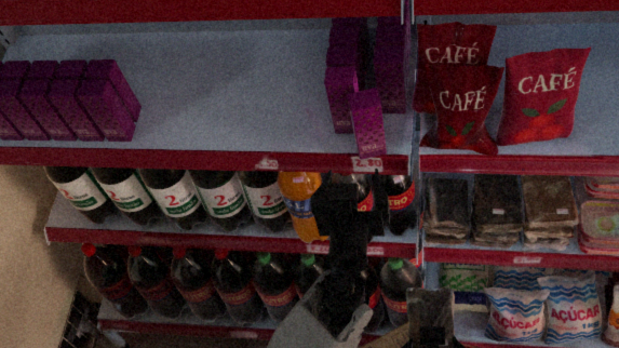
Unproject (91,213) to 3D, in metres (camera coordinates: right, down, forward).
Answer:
(-0.491, 0.089, 1.590)

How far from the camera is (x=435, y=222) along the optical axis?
1.43m

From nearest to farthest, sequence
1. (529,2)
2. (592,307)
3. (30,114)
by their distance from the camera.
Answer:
1. (529,2)
2. (30,114)
3. (592,307)

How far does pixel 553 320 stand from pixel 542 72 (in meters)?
0.79

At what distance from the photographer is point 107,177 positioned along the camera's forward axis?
1.45 meters

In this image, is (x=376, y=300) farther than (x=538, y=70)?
Yes

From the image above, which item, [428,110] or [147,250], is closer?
[428,110]

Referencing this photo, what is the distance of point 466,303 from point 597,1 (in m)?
1.05

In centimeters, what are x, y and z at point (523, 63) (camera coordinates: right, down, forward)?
(32.1, -16.6, 107.5)

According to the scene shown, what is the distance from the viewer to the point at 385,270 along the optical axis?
61.64 inches

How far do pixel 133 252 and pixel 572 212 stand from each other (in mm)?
952

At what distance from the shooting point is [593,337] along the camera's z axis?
1.68 m

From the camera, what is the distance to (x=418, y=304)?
134.7 cm

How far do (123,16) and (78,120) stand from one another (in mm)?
355

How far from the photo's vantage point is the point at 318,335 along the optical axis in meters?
1.00

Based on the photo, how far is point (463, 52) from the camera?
113.9cm

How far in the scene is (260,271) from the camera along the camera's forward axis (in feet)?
5.27
